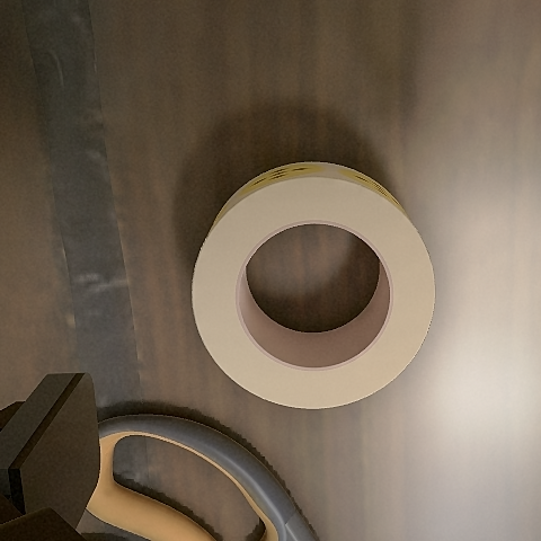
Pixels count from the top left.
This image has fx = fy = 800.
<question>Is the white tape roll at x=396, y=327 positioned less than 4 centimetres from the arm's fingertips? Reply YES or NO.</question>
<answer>NO</answer>
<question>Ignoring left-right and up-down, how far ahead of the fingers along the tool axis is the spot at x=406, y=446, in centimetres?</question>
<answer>8.3 centimetres along the approach axis.</answer>
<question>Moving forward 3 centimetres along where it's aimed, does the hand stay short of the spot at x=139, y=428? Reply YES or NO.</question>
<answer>YES</answer>
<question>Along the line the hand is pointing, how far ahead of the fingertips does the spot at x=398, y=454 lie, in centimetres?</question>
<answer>Looks like 8.3 centimetres.</answer>
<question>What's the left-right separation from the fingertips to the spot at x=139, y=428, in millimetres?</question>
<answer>Roughly 54 millimetres to the left.</answer>
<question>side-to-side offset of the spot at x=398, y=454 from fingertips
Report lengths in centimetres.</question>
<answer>About 2.4 centimetres to the right.</answer>
